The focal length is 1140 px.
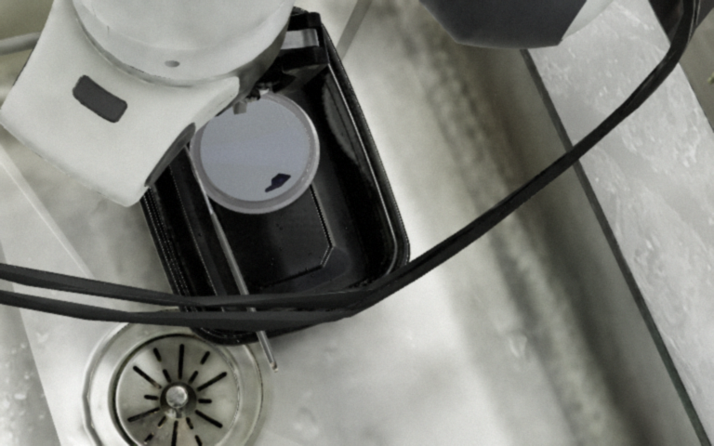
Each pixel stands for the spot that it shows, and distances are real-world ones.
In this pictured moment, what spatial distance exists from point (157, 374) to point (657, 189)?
0.355 metres

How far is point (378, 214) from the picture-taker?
761 millimetres

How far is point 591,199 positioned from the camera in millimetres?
673

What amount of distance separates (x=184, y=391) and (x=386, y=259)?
0.534 ft

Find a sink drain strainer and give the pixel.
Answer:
[183, 406]

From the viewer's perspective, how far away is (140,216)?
31.10 inches

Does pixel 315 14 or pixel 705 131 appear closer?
pixel 315 14

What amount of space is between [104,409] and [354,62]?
11.93 inches

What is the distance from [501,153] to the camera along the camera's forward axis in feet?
2.617

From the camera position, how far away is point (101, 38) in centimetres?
42.1

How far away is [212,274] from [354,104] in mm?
152

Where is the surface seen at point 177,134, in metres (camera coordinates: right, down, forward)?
(-0.070, -0.035, 0.445)

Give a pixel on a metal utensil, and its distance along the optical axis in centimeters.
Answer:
[224, 244], 74.0 centimeters

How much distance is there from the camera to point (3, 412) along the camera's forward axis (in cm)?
73.8

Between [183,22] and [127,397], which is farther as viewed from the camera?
[127,397]

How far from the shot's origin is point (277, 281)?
0.781 m

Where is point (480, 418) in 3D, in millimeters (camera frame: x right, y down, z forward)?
(83, 132, 765)

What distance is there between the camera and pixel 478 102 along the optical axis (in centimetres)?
80.8

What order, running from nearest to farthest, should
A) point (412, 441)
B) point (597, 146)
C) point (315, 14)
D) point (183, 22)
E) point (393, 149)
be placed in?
point (183, 22) < point (315, 14) < point (597, 146) < point (412, 441) < point (393, 149)
